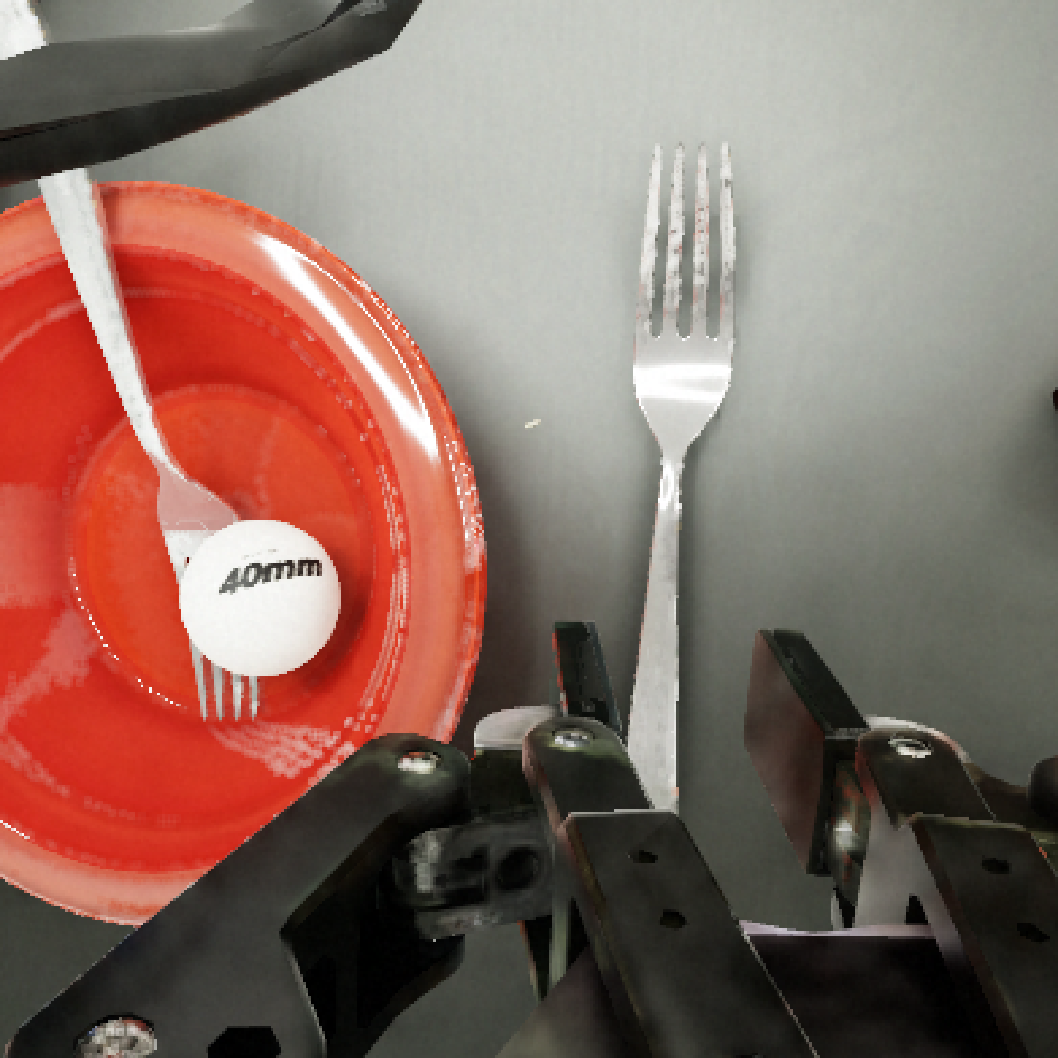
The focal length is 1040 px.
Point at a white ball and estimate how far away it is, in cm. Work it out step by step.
Position in the image: (247, 604)
Opposite edges: (181, 598), (340, 598)
Size in the image = 340 - 181 = 159 px
Physical size ≈ 3.9 cm
Distance = focal length · physical size / size in the image = 1040 · 3.9 / 159 = 25.5 cm
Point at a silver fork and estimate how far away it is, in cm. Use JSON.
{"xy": [209, 512], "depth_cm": 27.6}
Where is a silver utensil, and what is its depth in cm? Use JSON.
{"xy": [667, 385], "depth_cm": 26.2}
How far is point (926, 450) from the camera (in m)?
0.249
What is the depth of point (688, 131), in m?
0.258
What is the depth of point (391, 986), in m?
0.117
